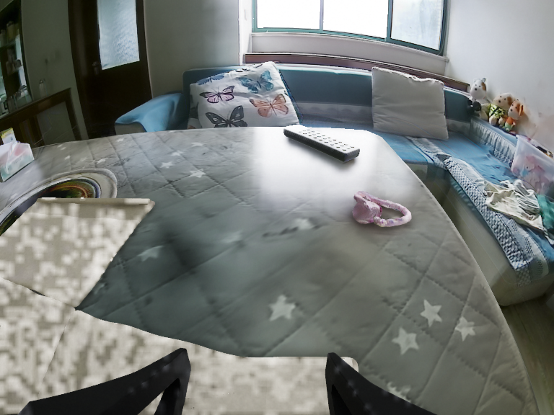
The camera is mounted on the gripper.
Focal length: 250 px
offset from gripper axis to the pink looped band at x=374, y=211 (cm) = right by 11.3 and up by 3.7
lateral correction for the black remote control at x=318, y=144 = right
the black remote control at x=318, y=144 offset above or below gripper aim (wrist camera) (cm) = up by 11.8
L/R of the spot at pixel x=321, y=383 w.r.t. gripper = right
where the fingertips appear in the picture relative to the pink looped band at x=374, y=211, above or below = below
